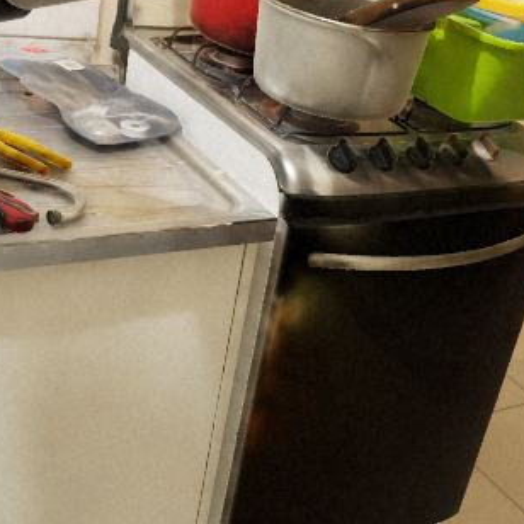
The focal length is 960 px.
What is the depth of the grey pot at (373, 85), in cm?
123.5
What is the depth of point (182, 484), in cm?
134.4
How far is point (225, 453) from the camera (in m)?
1.384
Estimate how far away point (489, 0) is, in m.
1.276
